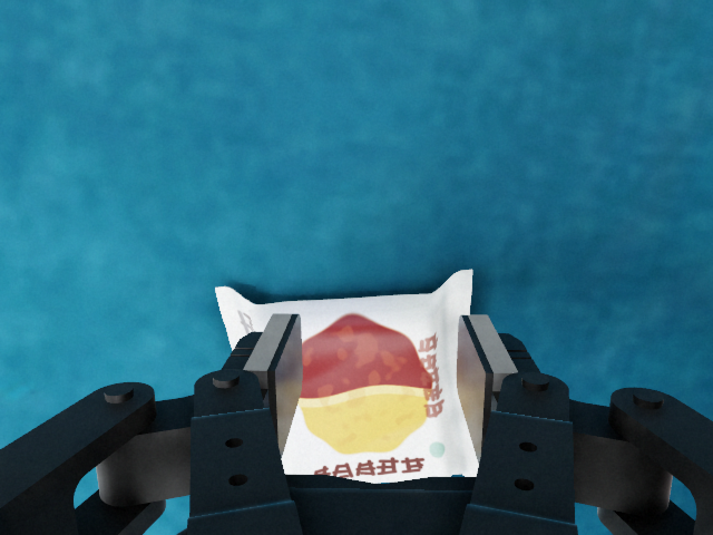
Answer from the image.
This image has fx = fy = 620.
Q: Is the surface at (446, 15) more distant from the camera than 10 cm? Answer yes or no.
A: yes
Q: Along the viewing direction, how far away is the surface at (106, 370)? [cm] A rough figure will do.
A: Roughly 26 cm.
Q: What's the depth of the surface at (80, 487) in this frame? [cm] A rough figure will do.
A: 27 cm from the camera.
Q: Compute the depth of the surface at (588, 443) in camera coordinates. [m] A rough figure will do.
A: Estimated at 0.11 m.
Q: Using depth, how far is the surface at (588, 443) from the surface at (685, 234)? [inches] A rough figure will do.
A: About 6 in apart.
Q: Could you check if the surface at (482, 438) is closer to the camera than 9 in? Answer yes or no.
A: yes
